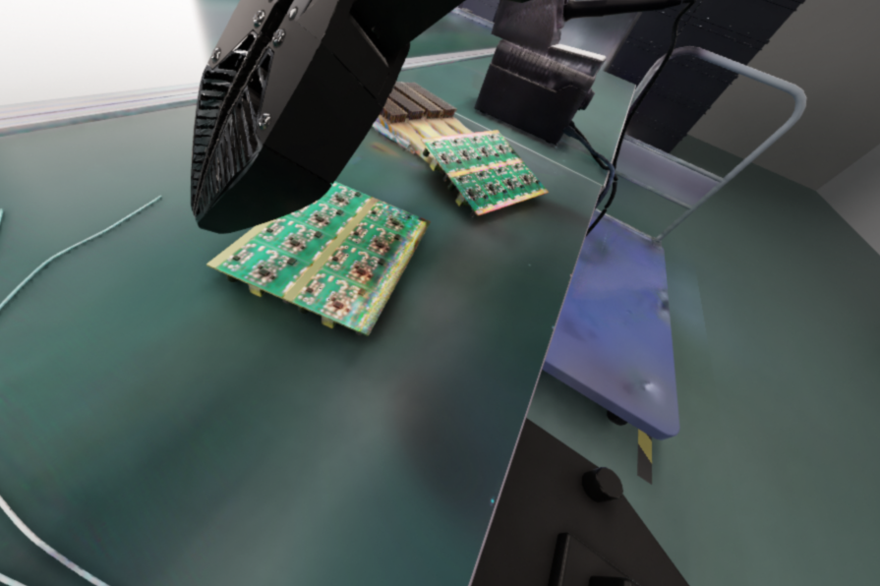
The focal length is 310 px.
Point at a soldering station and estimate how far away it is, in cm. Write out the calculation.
Location: (546, 87)
Edge pixels: (485, 75), (577, 110)
Span in pixels = √((577 - 485)² + (110 - 75)²) = 98 px
Physical span ≈ 14.4 cm
Depth = focal length · physical span / span in pixels = 310 · 14.4 / 98 = 45.6 cm
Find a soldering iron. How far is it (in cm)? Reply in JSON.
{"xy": [612, 6], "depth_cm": 39.9}
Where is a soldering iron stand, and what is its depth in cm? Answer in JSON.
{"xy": [512, 26], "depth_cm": 43.5}
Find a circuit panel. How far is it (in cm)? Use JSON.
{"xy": [359, 231], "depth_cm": 22.0}
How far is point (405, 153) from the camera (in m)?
0.35
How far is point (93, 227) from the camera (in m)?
0.18
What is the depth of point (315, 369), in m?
0.16
